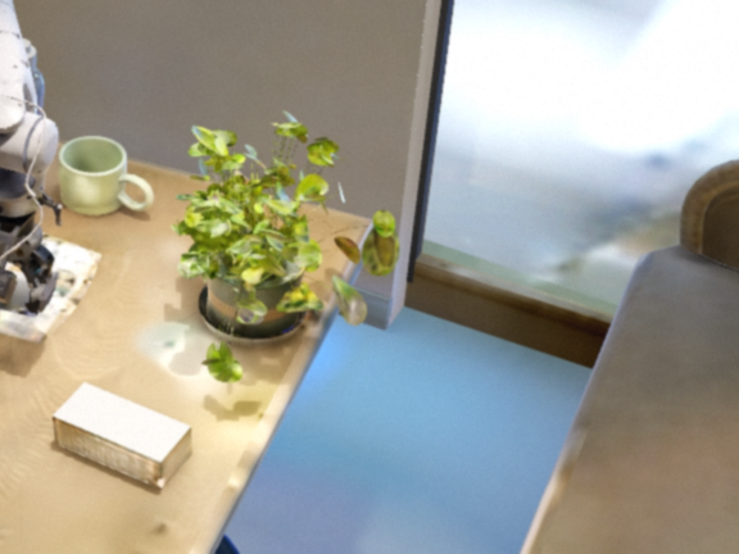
How far back from the lens is the spot at pixel column 25, row 77?
a. 4.71 m
b. 1.07 m
c. 2.24 m
d. 0.51 m
=> c
I want the depth gap: how far behind the white box at column 78, row 421 is the light green mug at column 98, row 190?
a. 0.18 m
b. 0.80 m
c. 0.09 m
d. 0.38 m
=> d
How far does the camera sit from the dark plant saucer at column 282, row 336?
a. 0.24 m
b. 1.14 m
c. 0.52 m
d. 2.50 m
=> d
Tell me the distance from the viewpoint to the spot at pixel column 5, row 131.
a. 1.04 m
b. 2.20 m
c. 3.20 m
d. 1.51 m
=> b
The spot at pixel column 33, row 167 and the spot at pixel column 73, row 286: which one is nearer to the camera?
a. the spot at pixel column 33, row 167
b. the spot at pixel column 73, row 286
=> a
Distance between the spot at pixel column 37, row 140 and the dark plant saucer at column 282, row 336 please
a. 1.05 m
b. 0.49 m
=> b
Can you tell how far the green potted plant at column 259, row 284 is from the camera?
a. 1.44 m
b. 2.45 m
=> b
Which would the camera see as farther away: the spot at pixel column 37, row 140 or the spot at pixel column 91, row 157?
a. the spot at pixel column 37, row 140
b. the spot at pixel column 91, row 157
=> b
